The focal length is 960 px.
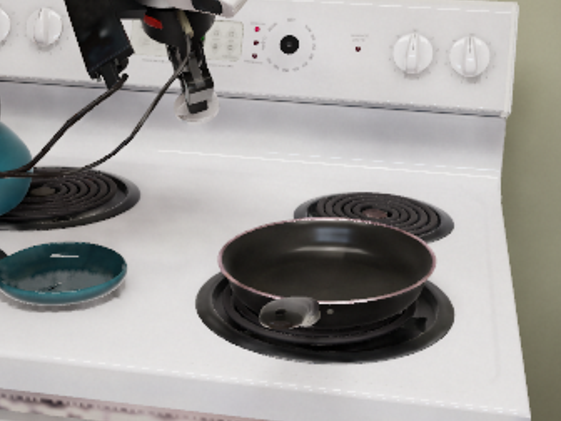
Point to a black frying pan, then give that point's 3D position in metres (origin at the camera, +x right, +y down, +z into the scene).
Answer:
(341,271), at (0.061, 0.061, 0.965)

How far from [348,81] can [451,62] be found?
0.134 m

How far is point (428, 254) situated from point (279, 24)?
0.456m

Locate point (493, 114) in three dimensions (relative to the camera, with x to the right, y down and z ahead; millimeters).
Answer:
(279, -126, 1245)

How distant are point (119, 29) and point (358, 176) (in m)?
0.512

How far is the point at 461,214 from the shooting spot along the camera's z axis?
118.2 cm

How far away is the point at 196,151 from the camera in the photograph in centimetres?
134.5

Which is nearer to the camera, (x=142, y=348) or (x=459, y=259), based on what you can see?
(x=142, y=348)

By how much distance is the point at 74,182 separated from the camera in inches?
48.38

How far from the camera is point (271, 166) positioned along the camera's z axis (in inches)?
52.05

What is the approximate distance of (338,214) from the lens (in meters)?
1.137

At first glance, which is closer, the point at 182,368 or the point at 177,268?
the point at 182,368

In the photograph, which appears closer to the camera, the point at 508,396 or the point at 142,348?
the point at 508,396

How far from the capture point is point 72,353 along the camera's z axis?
2.643 ft

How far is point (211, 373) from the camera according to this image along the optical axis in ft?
2.561

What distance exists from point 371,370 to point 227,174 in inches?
21.74

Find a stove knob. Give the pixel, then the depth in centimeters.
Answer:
[418, 55], 119.8 centimeters

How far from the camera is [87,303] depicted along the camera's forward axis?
2.984ft

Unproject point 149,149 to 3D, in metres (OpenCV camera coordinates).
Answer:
(-0.185, -0.086, 1.355)

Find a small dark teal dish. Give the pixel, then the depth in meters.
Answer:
[75,276], 0.956 meters
